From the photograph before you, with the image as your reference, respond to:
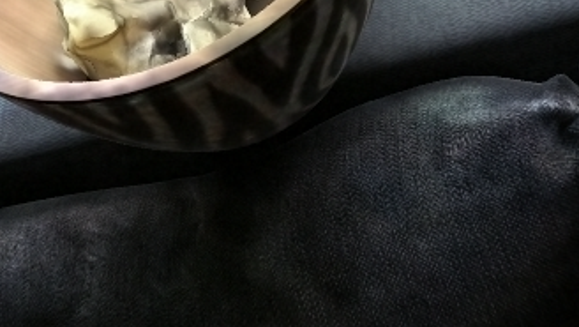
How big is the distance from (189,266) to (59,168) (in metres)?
0.168

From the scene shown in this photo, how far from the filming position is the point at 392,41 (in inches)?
39.10

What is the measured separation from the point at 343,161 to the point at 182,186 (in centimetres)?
12.4

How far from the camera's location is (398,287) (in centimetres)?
91.1

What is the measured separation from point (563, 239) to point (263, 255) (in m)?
0.183

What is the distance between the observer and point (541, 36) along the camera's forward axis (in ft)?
3.189

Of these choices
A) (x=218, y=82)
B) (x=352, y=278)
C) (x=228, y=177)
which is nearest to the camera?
(x=218, y=82)

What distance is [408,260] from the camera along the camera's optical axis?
2.989ft

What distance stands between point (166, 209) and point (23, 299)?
11.3cm

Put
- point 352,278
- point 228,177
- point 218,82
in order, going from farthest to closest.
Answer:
point 228,177 → point 352,278 → point 218,82

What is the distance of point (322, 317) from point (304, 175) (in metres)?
0.095

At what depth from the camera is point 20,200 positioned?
1113mm

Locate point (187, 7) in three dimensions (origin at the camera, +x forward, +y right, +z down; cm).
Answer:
(97.8, -6.5, -10.0)

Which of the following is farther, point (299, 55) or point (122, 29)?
point (122, 29)

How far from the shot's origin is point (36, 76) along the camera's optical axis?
97.6 cm

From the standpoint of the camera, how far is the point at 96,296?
98.4 cm

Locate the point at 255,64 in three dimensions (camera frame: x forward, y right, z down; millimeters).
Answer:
(841, -19, -55)

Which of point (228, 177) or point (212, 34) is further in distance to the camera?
point (228, 177)

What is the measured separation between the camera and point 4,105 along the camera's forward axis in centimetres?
109.3

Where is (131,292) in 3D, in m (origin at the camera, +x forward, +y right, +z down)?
(0.972, -0.101, 0.083)

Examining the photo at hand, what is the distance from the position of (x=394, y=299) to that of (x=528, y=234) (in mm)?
88

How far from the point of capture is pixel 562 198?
899 millimetres

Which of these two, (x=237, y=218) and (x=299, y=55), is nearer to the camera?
(x=299, y=55)
